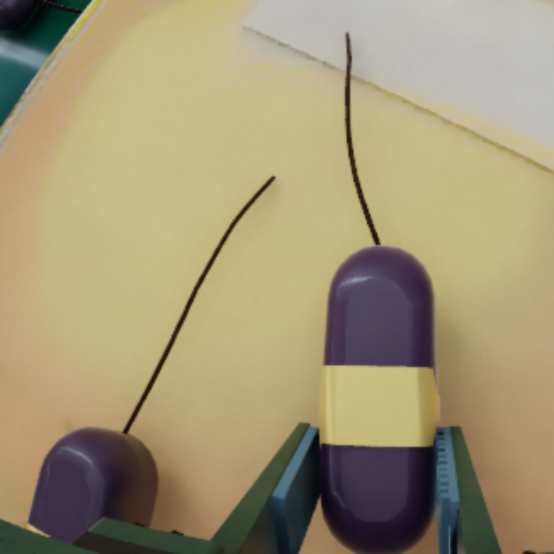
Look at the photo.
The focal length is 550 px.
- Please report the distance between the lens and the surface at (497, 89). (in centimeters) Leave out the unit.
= 21.8
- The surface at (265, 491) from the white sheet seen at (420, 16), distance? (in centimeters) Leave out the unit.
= 22.3
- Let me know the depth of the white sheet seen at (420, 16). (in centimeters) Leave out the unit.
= 23.9
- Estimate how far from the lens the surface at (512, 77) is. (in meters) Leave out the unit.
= 0.218
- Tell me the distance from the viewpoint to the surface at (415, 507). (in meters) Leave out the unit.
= 0.143
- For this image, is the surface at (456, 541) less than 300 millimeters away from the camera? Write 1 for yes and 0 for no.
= 1
